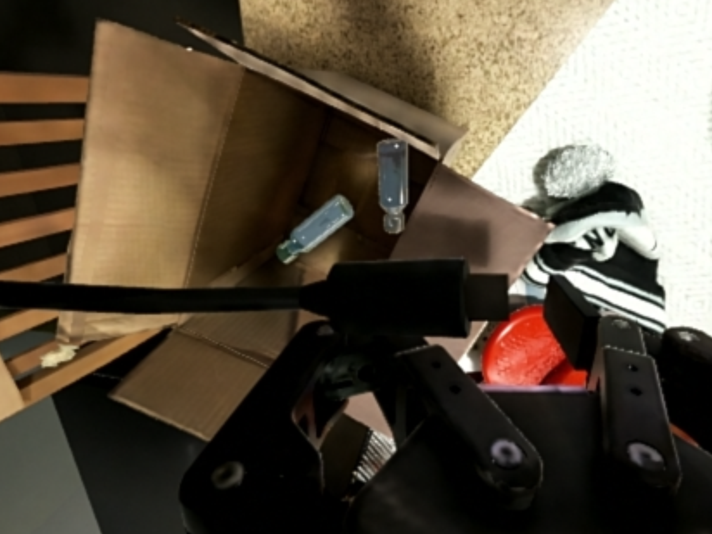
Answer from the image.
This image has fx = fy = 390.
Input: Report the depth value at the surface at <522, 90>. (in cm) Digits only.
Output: 37.6
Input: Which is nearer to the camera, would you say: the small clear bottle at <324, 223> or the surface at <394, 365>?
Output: surface at <394, 365>
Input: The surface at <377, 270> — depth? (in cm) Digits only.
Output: 7.1
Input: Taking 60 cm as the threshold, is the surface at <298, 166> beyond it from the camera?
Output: no
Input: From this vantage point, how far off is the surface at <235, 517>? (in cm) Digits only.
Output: 7.2
